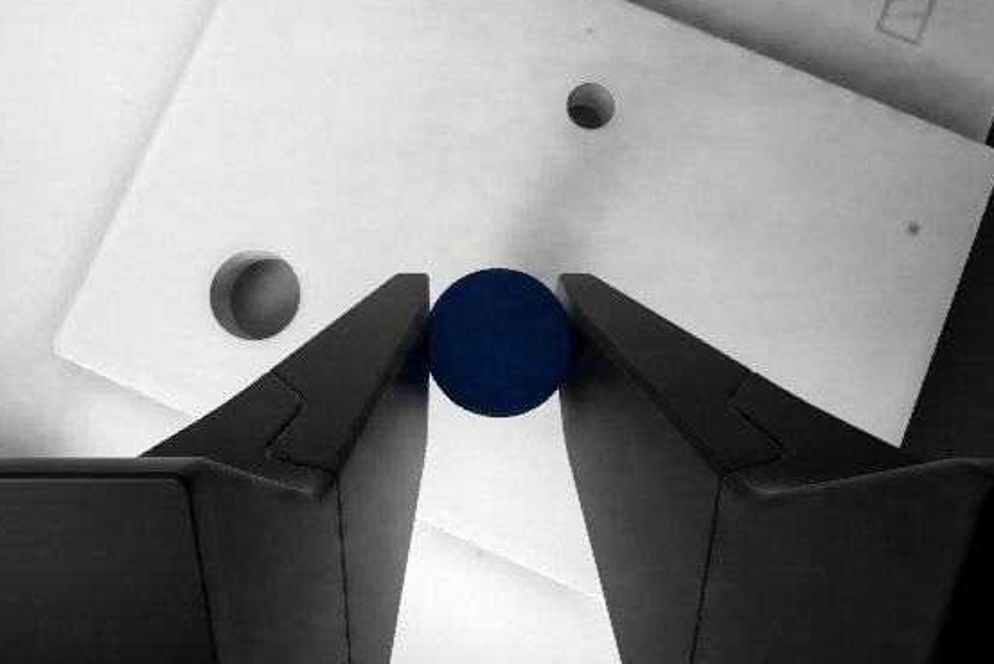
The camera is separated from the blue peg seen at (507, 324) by 9 cm.
